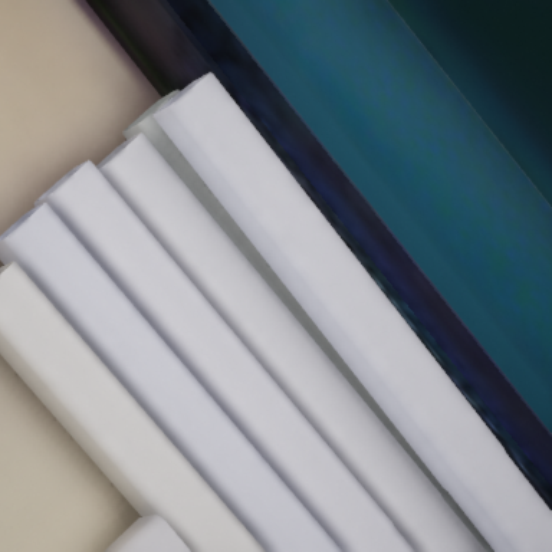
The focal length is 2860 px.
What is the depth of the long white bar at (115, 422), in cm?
84.6
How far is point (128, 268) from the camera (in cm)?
83.1
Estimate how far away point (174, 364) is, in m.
0.83
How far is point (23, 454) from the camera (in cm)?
83.2
